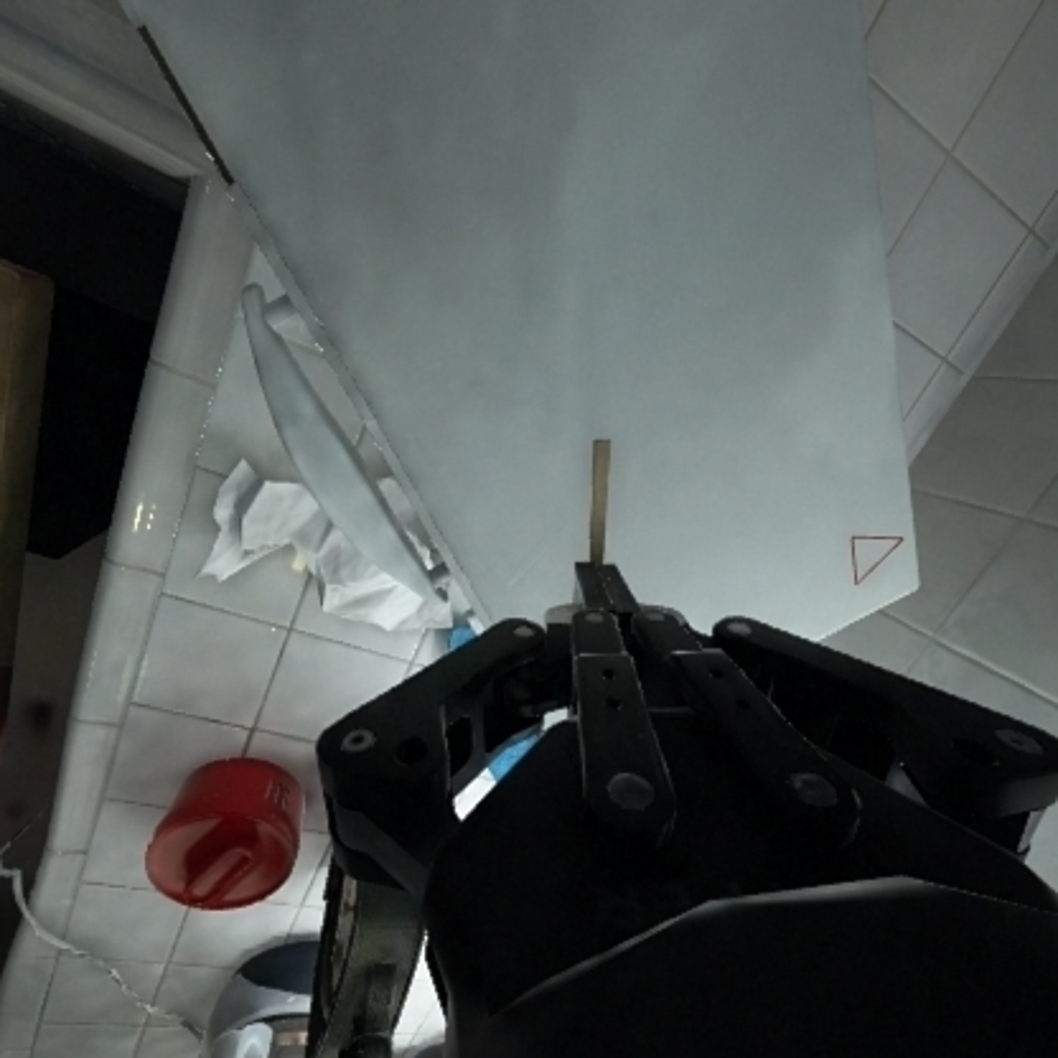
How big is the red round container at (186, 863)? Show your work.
True size ≈ 11.6 cm
Edge pixels: (165, 813), (297, 856)
Apparent size = √((297 - 165)² + (856 - 813)²) = 139 px
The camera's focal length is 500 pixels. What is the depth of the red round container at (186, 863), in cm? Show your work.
Distance = focal length · true size / apparent size = 500 · 11.6 / 139 = 41.7 cm
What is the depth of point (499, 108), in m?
0.163
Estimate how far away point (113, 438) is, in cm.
89.2
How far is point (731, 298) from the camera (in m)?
0.199
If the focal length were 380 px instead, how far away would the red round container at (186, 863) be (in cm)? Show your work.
Distance = focal length · true size / apparent size = 380 · 11.6 / 139 = 31.7 cm
